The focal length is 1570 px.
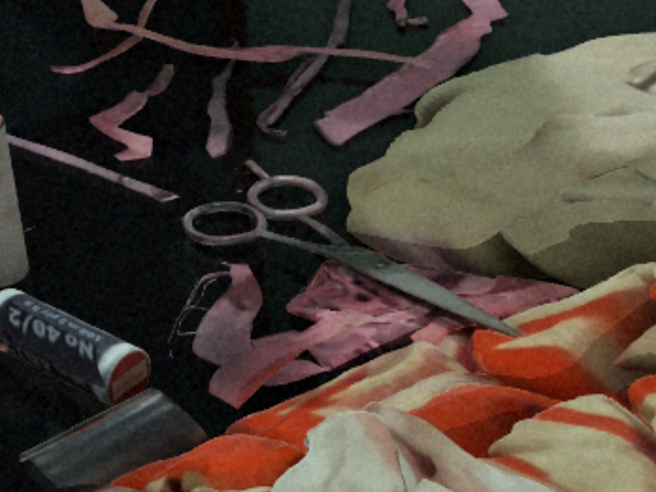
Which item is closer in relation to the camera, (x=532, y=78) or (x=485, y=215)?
(x=485, y=215)

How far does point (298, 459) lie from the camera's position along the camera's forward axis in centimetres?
40.4

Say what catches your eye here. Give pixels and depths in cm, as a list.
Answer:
- silver scissors (338,249): 54.7 cm
- pink fabric offcut (451,46): 69.7 cm

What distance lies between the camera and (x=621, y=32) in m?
0.71

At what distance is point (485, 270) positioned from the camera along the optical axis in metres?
0.54

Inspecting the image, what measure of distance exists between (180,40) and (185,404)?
0.25 m

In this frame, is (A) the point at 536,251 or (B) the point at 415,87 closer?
(A) the point at 536,251

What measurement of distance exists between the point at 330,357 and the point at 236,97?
19.3 centimetres

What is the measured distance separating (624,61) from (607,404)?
250 mm

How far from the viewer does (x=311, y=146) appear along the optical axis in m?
0.63

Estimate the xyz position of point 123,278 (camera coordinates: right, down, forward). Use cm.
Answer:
(-7.2, 1.1, 55.4)

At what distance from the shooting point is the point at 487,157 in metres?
0.59

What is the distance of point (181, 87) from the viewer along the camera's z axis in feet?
2.22

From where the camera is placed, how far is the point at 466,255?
21.09 inches

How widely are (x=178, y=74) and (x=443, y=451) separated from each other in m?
0.33

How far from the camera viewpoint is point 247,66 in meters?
0.69

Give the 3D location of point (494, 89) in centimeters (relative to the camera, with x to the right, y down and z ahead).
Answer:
(6.8, -6.4, 64.3)
